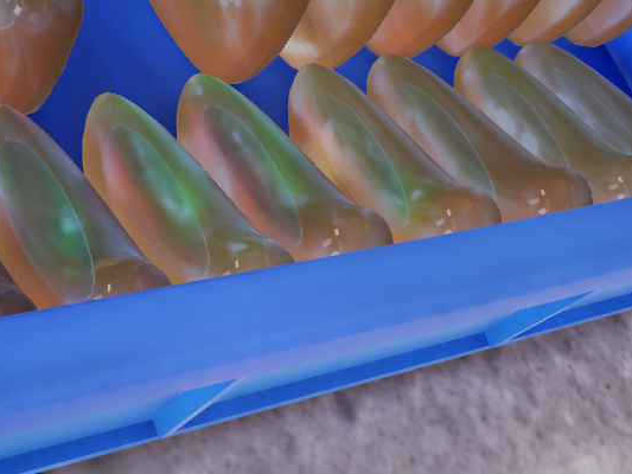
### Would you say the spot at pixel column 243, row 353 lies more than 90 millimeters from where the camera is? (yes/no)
yes

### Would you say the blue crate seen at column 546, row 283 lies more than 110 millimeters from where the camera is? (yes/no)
yes

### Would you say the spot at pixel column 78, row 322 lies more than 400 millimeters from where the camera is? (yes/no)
no

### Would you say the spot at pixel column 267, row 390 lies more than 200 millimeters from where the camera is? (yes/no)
yes

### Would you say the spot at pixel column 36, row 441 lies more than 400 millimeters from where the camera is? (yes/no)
no

